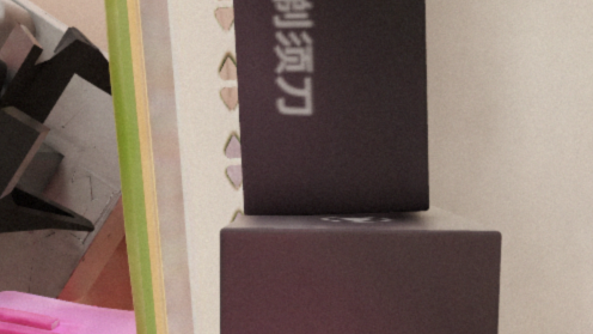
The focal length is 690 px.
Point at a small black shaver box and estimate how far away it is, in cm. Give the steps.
Location: (340, 16)
Opposite edges: (235, 48), (426, 44)
Span in the image = sqrt((426 - 235)^2 + (48 - 44)^2) = 191 px
True span: about 3.5 cm
Distance = focal length * true span / span in the image = 690 * 3.5 / 191 = 12.6 cm
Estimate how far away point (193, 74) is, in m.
0.221
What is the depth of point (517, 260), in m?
0.230
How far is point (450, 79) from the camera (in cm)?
22.3
